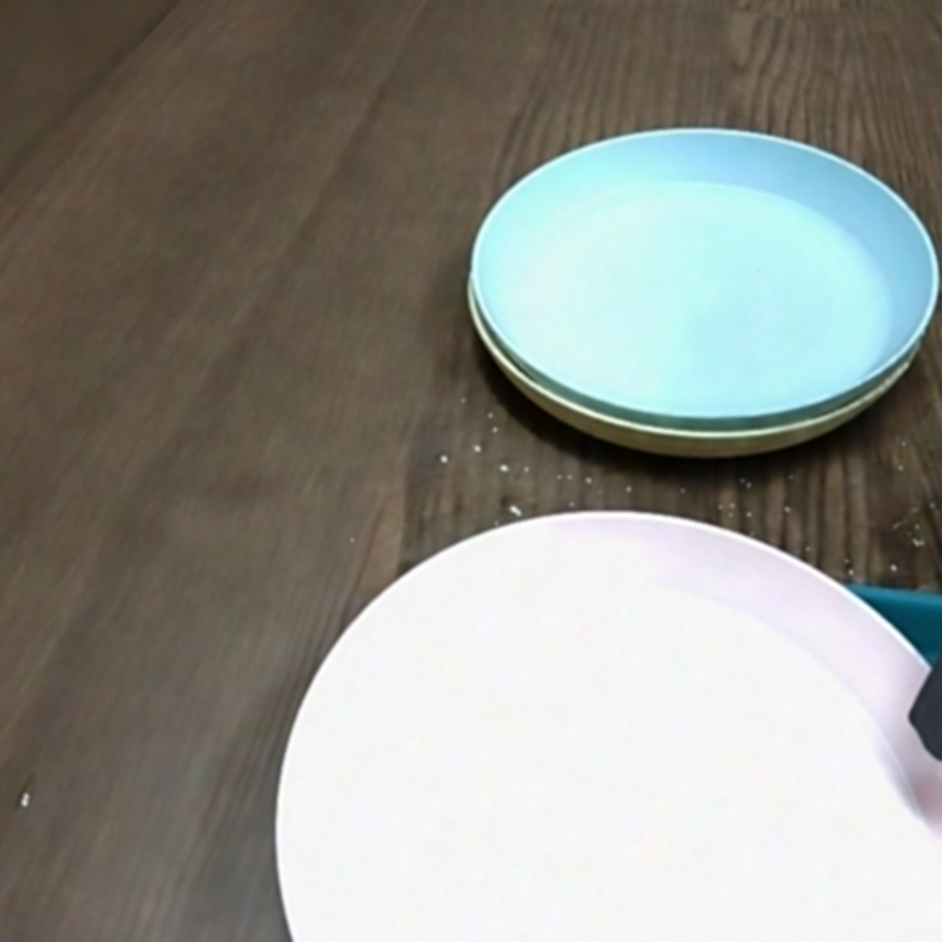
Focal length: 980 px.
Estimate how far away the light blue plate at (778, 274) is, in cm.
38.9
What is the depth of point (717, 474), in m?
0.37
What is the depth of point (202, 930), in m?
0.26
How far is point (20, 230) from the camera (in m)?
0.47
